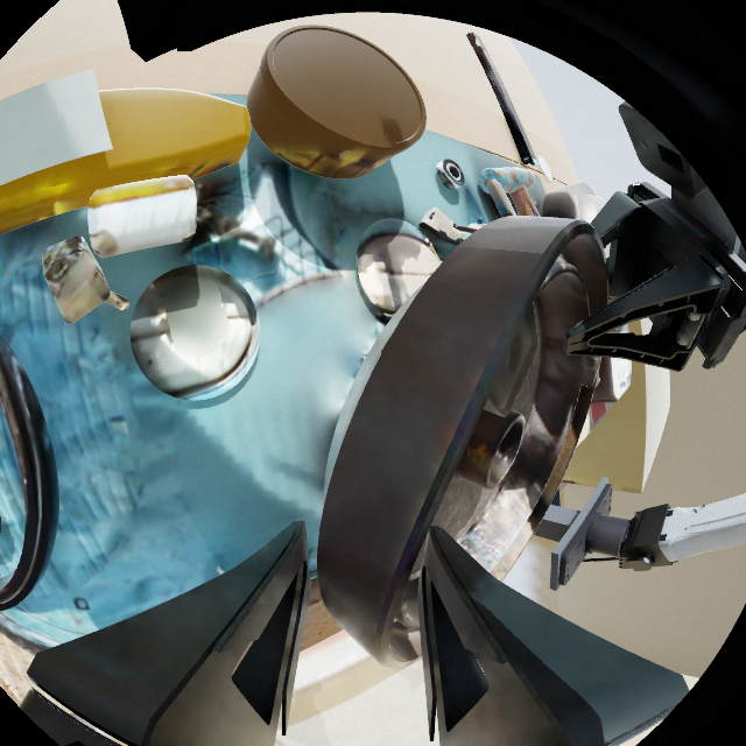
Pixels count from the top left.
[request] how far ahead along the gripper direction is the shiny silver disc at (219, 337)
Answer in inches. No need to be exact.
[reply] Approx. 3 inches
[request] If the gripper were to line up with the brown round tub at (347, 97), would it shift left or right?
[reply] Left
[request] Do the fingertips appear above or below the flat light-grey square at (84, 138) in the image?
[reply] Below
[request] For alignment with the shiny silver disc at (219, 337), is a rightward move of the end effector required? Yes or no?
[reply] No
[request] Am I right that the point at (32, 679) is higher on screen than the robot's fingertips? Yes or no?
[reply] No
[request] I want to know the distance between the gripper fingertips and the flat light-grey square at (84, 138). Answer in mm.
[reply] Approx. 192 millimetres
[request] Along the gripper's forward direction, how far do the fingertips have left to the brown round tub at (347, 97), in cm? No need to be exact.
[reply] Approx. 11 centimetres
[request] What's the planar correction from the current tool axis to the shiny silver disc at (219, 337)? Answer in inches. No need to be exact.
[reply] 3 inches left, 2 inches up
